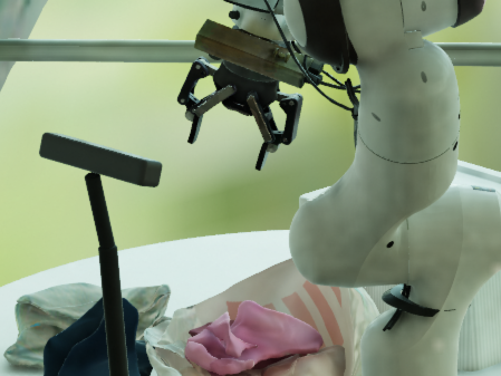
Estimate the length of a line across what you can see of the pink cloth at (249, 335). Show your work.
Actual span ≈ 16.3 cm
Edges: (185, 354), (301, 321)
Apparent span = √((301 - 185)² + (354 - 321)²) = 121 px
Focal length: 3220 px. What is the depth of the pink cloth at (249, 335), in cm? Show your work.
Distance = focal length · actual span / apparent span = 3220 · 16.3 / 121 = 433.8 cm
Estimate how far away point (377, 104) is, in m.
3.384
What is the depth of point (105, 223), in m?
3.639
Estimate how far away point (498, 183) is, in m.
4.546
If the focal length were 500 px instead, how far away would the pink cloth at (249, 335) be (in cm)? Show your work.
Distance = focal length · actual span / apparent span = 500 · 16.3 / 121 = 67.4 cm
